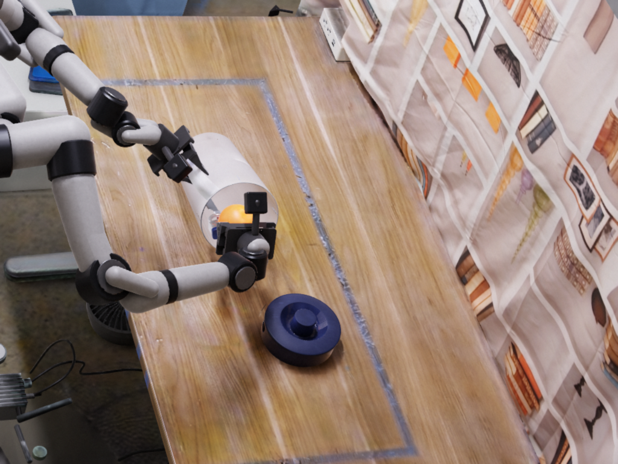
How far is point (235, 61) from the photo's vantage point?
445.4cm

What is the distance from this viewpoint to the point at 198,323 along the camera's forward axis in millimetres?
3892

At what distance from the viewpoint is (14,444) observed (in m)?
4.650

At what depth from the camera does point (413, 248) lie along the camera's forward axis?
419.2 centimetres

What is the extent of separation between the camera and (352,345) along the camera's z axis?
155.80 inches

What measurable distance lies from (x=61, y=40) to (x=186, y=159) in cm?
34.2

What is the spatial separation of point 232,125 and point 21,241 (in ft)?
3.313

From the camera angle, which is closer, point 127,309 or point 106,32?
point 127,309

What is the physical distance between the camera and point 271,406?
12.454ft

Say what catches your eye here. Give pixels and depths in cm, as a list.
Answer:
- dark blue disc (291,319): 391.8 cm

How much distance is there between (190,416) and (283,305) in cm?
32.5

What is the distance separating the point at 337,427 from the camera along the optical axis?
12.474ft

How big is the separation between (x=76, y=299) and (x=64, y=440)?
453 mm

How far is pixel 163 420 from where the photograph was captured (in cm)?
370.5

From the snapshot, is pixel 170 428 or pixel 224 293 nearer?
pixel 170 428

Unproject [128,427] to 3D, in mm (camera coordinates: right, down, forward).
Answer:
(-440, 477, 4771)

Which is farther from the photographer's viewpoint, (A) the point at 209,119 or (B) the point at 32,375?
(B) the point at 32,375

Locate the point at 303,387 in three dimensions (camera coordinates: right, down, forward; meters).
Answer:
(-0.011, 0.306, 3.848)
